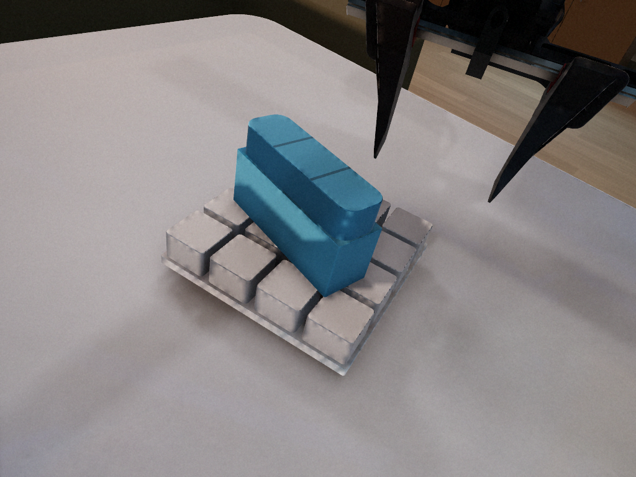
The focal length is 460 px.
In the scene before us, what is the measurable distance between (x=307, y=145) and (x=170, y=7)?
4.693ft

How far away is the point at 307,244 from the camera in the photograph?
24.6 cm

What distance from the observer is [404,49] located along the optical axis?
0.255 meters

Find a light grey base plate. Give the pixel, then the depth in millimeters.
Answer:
[230, 264], 255 millimeters

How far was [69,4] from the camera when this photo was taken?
1.218 m

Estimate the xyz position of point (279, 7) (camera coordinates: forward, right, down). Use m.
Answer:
(1.475, -0.123, -0.736)

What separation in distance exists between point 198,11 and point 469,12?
57.94 inches

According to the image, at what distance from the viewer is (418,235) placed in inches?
12.00

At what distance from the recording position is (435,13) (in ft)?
0.862

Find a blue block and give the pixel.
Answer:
[313,210]

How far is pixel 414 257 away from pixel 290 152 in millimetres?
116

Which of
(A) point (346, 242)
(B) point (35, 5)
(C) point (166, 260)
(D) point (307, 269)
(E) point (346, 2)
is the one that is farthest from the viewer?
(E) point (346, 2)

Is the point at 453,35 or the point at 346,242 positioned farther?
the point at 453,35

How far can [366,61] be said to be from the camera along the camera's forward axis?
1.347 metres

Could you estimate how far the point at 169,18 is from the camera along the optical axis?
4.778ft

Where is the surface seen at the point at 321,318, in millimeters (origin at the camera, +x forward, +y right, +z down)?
(239, 2, 41)

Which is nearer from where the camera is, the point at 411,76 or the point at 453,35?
the point at 453,35

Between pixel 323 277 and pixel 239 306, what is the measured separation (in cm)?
5.2

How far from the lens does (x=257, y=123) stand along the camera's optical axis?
26.0cm
